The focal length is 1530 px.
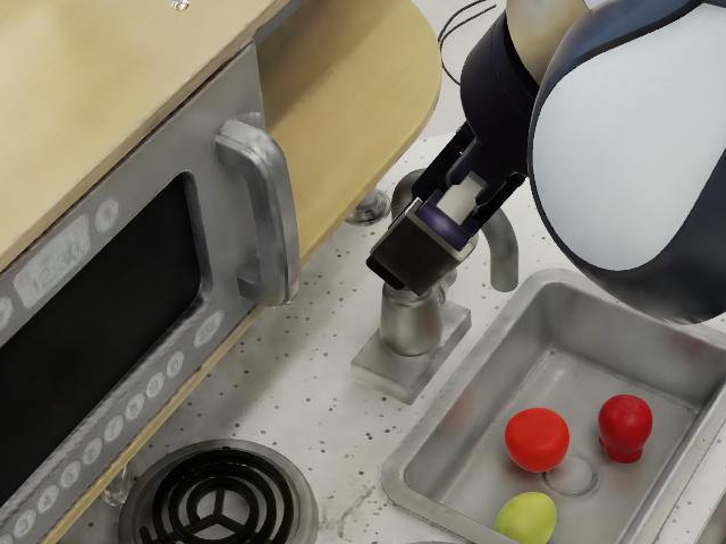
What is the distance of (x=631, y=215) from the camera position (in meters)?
0.438

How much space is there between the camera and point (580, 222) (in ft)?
1.489

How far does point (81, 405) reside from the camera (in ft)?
2.461

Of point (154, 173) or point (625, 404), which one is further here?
point (625, 404)

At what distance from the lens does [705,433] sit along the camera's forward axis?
3.516 feet

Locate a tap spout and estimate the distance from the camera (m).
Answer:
[507, 262], 0.996 m

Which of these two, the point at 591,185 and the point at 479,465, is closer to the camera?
the point at 591,185

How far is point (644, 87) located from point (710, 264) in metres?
0.054

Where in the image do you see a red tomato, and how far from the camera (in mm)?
(528, 432), 1121 mm

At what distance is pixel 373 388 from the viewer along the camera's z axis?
112.1 cm

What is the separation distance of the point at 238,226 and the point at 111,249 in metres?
0.095

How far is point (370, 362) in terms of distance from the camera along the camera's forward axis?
3.663 feet

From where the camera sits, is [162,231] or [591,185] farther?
[162,231]

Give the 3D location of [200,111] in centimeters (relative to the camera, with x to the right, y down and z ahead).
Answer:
(-7.7, -7.6, 72.8)

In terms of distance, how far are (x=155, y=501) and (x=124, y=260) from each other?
0.346 metres

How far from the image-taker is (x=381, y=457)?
3.540 ft

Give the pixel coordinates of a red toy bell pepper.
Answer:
(626,442)

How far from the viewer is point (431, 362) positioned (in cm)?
111.5

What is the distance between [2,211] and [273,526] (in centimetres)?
43.5

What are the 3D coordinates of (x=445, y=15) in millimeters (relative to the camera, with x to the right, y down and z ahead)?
(126, -395, 2355)
